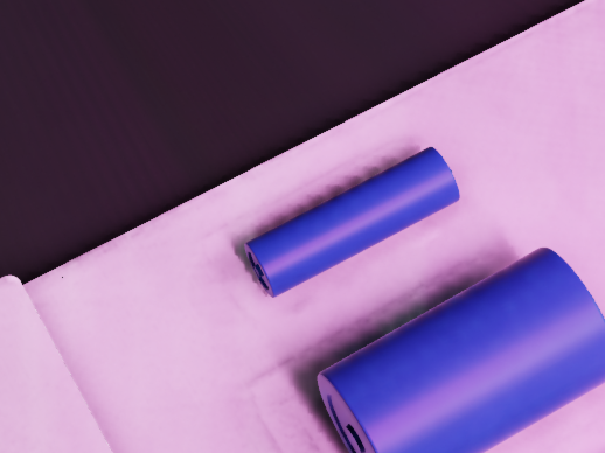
the thin blue cylinder located at (335, 241) measured width: 0.014m.
true width of the large blue cylinder located at (547, 334): 0.032m.
the thin blue cylinder located at (335, 241) length estimate: 0.051m.
the large blue cylinder located at (547, 334) long side: 0.062m.
the thin blue cylinder located at (335, 241) camera depth: 0.604m.
